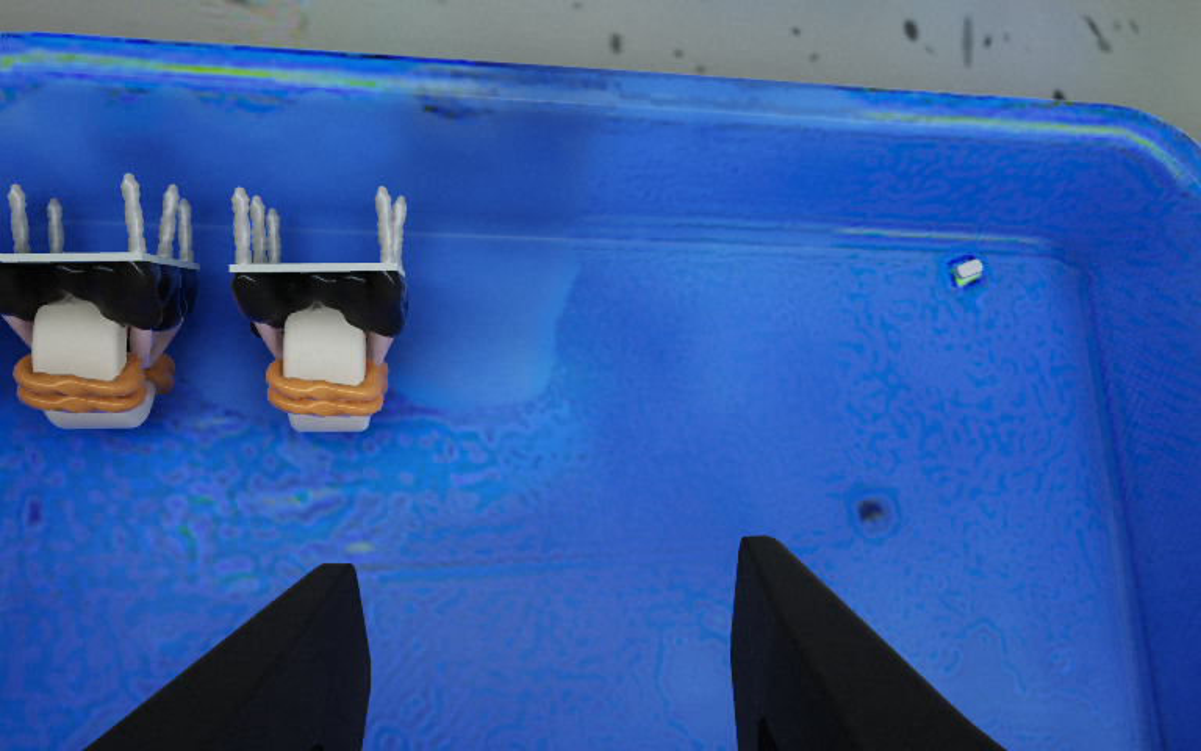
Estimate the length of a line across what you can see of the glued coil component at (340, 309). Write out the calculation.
Actual span ≈ 2.6 cm
Edges: (239, 309), (408, 309)
Span in pixels = 408 - 239 = 169 px
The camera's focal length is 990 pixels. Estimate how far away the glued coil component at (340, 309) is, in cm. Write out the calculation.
Distance = focal length · actual span / span in pixels = 990 · 2.6 / 169 = 15.2 cm
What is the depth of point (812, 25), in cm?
22.7
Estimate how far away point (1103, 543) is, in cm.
20.0
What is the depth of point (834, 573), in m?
0.19
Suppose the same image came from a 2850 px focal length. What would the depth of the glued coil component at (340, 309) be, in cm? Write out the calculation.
Distance = focal length · actual span / span in pixels = 2850 · 2.6 / 169 = 43.8 cm
